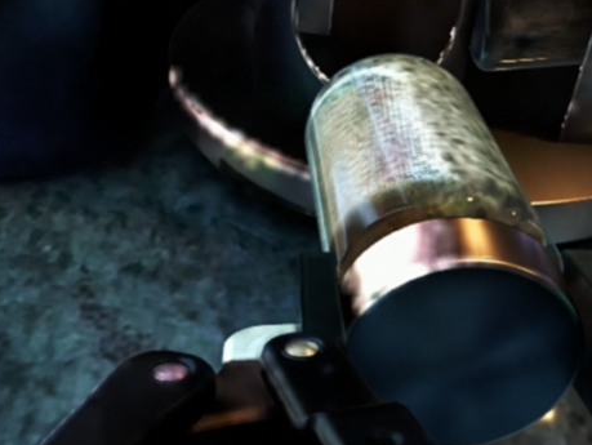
Operator: Estimate, in the real 3D scene, the distance from the spot at pixel (299,359) to the spot at pixel (584,61). Give it in centimetres.
Robot: 16.4 cm
Operator: Please tell me the depth of the spot at pixel (200,225) as seen from the camera. Give it in centimetres.
Robot: 26.3 cm
Operator: Is it more than 28 cm from the camera to the spot at pixel (299,359)?
Robot: nope
Operator: Okay, the spot at pixel (41,394) versus the spot at pixel (360,437): which one's closer to the camera?
Robot: the spot at pixel (360,437)
Operator: Estimate the true distance between the spot at pixel (360,437) and the spot at pixel (41,394). Give it in centimetres.
Robot: 13.5 cm
Operator: Does the spot at pixel (471,400) or the spot at pixel (339,0) sit farther from the camera?
Robot: the spot at pixel (339,0)
Operator: What's the distance between the spot at pixel (339,0) and the spot at pixel (200,225), in centimetres?
Robot: 13.1 cm
